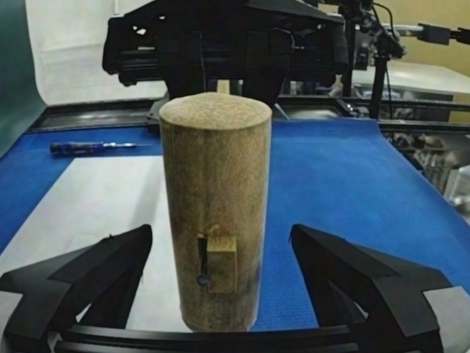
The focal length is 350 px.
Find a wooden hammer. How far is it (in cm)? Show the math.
Pixel: (212, 268)
Endpoints: (168, 206), (266, 206)
Size in the image = 266 - 168 = 98 px
True size ~ 4.0 cm
Depth = focal length * true size / size in the image = 350 * 4.0 / 98 = 14.3 cm
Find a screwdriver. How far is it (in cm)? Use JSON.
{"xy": [72, 148], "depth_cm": 53.3}
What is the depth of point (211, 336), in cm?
8.4
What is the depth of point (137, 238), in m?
0.140
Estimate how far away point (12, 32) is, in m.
0.605
